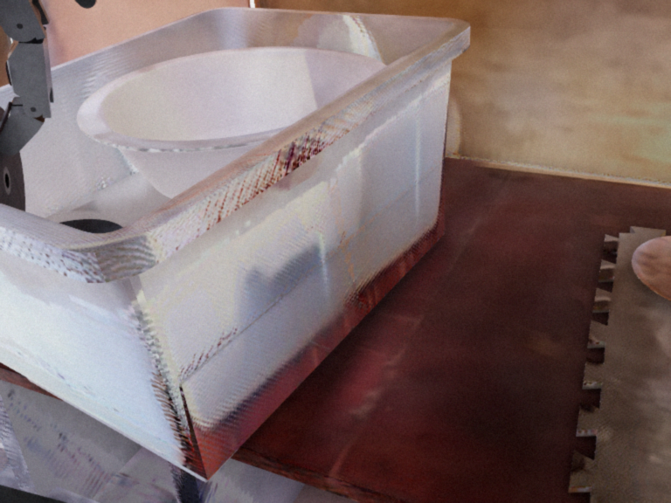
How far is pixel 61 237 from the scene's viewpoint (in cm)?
44.1

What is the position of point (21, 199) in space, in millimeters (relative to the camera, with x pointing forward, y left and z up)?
(726, 345, 57)

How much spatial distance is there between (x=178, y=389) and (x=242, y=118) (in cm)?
47.9

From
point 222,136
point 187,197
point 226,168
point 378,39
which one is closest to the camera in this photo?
point 187,197

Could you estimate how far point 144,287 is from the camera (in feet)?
1.542

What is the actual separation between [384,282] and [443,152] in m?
0.190

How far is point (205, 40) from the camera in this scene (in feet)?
3.176

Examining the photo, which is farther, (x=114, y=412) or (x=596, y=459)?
(x=114, y=412)

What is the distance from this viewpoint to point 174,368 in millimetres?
520

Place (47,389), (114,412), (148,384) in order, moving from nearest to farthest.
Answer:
(148,384), (114,412), (47,389)

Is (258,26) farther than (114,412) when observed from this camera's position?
Yes

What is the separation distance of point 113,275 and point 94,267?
12 mm

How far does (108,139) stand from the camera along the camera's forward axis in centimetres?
65.8

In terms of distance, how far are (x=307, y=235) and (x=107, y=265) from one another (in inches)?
9.29

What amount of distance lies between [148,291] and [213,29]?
61.7 centimetres

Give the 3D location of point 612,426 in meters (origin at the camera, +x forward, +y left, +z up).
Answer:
(0.596, -0.249, -0.158)

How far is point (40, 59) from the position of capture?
589mm

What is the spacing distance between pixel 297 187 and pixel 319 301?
0.138 m

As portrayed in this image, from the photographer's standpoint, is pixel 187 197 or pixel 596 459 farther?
pixel 596 459

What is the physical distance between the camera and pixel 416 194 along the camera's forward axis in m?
0.811

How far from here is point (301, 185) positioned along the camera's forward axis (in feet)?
1.960

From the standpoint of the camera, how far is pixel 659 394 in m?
0.624

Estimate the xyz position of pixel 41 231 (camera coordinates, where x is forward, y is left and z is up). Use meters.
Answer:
(0.451, 0.200, 0.013)
